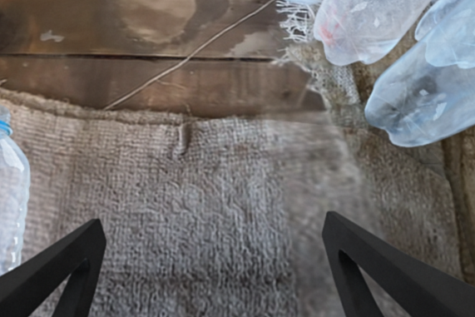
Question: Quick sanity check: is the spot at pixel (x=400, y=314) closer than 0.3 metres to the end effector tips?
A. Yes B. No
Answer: A

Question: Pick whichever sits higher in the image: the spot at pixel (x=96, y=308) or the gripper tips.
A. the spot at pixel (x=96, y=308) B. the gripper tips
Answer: B

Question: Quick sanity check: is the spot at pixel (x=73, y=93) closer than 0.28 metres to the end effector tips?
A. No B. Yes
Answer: B

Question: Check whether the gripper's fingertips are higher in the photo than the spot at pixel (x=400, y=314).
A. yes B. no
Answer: A

